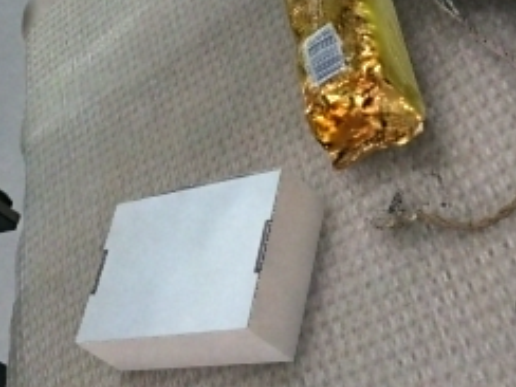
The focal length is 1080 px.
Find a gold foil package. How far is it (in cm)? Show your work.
Pixel: (333, 56)
Edges: (296, 41), (399, 25)
Size in the image = sqrt((399 - 296)^2 + (41 - 25)^2) = 104 px
Actual size: about 5.7 cm
Depth = focal length * actual size / size in the image = 1080 * 5.7 / 104 = 59.2 cm
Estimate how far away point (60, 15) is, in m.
0.939
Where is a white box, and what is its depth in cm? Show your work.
Pixel: (237, 246)
Edges: (195, 184), (206, 365)
Size in the image = sqrt((206 - 195)^2 + (365 - 184)^2) = 181 px
Actual size: about 10.3 cm
Depth = focal length * actual size / size in the image = 1080 * 10.3 / 181 = 61.5 cm
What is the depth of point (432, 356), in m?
0.495
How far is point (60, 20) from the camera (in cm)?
93.5
